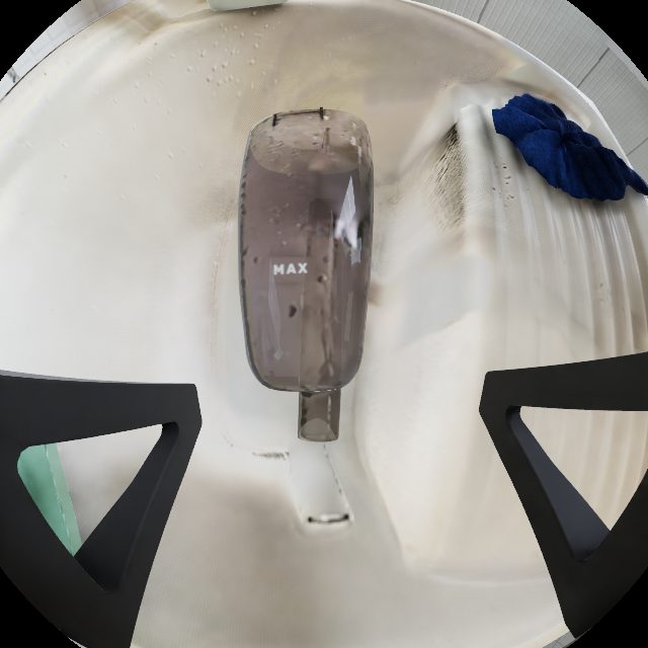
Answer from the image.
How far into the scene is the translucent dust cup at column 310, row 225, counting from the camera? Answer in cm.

18 centimeters

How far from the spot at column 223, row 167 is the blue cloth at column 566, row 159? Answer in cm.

33 centimeters

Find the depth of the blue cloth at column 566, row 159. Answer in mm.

132 millimeters

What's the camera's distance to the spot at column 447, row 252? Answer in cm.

18 centimeters

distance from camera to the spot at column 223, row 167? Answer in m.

0.26 meters

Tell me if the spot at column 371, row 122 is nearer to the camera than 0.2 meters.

nope

